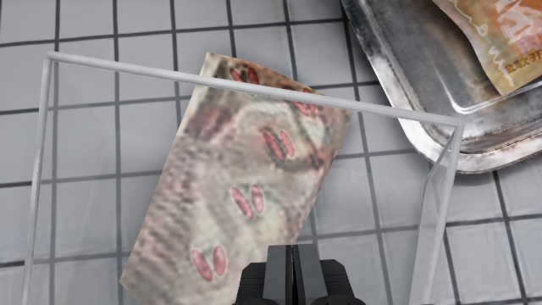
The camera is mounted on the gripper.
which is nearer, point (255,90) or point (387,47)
point (255,90)
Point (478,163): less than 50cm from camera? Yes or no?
yes
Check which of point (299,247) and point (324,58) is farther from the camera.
point (324,58)
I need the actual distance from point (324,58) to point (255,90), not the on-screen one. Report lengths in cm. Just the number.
12.0
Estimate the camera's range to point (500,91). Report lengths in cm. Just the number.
32.8
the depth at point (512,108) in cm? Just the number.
33.9
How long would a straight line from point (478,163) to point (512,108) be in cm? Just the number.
5.2
